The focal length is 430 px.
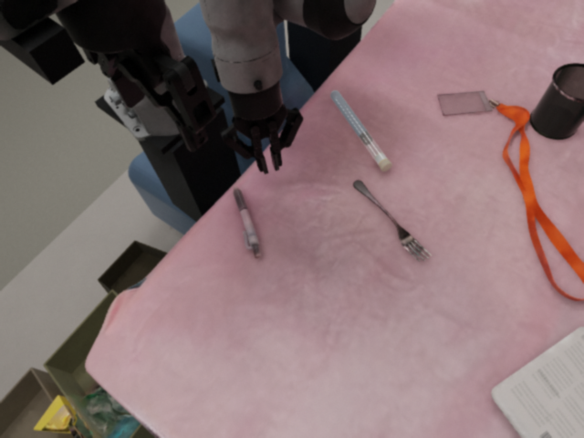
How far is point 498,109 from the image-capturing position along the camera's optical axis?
834 mm

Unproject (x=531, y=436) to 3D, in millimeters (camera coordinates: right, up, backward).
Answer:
(305, -277, -554)

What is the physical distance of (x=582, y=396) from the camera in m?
0.574

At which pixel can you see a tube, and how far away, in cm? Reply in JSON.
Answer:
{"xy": [376, 156], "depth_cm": 77.9}

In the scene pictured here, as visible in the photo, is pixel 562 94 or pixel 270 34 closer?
pixel 270 34

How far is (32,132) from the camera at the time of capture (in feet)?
5.932

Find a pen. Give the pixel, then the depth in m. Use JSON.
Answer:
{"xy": [248, 228], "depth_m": 0.721}

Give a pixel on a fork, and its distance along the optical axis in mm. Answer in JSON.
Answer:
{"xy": [406, 237], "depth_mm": 711}

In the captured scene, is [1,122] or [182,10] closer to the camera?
[1,122]

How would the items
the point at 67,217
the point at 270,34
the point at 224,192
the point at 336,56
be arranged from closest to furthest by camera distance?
the point at 270,34 → the point at 224,192 → the point at 336,56 → the point at 67,217

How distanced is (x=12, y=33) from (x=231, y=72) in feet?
1.095

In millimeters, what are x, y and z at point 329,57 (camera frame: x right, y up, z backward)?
(97, 413, -1108)

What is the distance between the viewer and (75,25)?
0.958 feet

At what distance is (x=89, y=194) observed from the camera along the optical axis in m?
1.641

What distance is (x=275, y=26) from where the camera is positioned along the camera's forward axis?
57.1cm

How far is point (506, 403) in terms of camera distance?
0.574 meters

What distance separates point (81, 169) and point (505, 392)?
5.357ft

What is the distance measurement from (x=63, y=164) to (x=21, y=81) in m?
0.570

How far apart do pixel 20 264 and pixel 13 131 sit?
64.2 centimetres

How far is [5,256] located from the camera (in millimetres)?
1529
